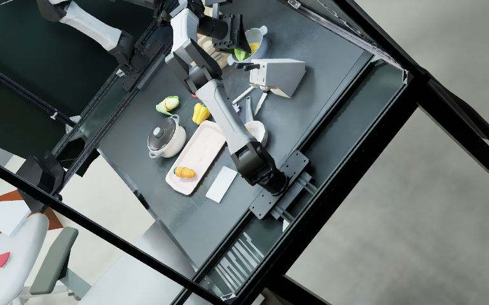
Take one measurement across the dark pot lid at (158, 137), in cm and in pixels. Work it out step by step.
Physical size ≈ 11.3 cm
Edge pixels: (151, 149), (172, 118)
Size in pixels = √((172 - 151)² + (149 - 118)²) = 37 px
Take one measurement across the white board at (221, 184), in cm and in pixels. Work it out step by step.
Physical size ≈ 9.9 cm
Edge pixels: (212, 199), (231, 169)
Size in pixels = √((231 - 212)² + (199 - 169)²) = 36 px
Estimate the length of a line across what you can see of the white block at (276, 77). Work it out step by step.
Physical size ≈ 9.7 cm
Edge pixels: (273, 92), (280, 58)
Size in pixels = √((280 - 273)² + (92 - 58)²) = 35 px
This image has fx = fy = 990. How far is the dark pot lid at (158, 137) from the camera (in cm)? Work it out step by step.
Distance = focal length · physical size / size in pixels = 990 · 11.3 / 37 = 302.4 cm
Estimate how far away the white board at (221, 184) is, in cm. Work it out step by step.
Distance = focal length · physical size / size in pixels = 990 · 9.9 / 36 = 272.2 cm
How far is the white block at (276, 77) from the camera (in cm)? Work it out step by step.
Distance = focal length · physical size / size in pixels = 990 · 9.7 / 35 = 274.4 cm
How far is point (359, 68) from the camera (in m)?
2.634
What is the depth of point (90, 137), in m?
3.361
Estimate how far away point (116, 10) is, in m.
3.378
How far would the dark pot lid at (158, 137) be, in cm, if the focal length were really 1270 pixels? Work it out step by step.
Distance = focal length · physical size / size in pixels = 1270 · 11.3 / 37 = 387.9 cm
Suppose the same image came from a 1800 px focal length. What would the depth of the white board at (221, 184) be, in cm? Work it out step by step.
Distance = focal length · physical size / size in pixels = 1800 · 9.9 / 36 = 495.0 cm
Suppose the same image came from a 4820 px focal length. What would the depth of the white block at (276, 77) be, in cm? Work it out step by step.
Distance = focal length · physical size / size in pixels = 4820 · 9.7 / 35 = 1335.8 cm
